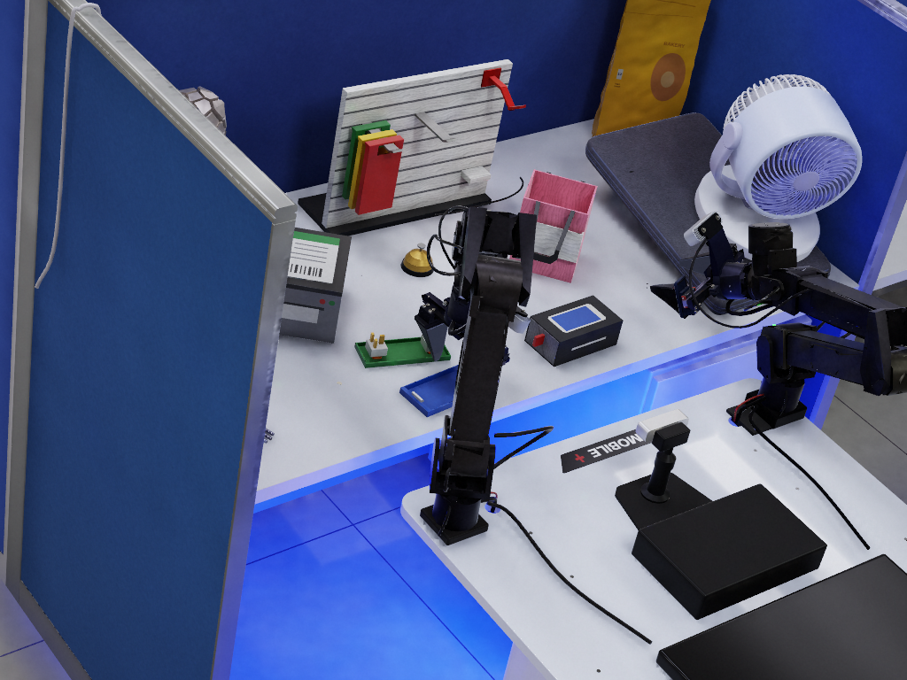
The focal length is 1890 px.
Width of the phone box at pixel (579, 332) please. Answer in m. approximately 0.09 metres
Work out how far the bell at pixel (411, 264) is from the carrier at pixel (555, 251). Answer in m. approximately 0.23 metres
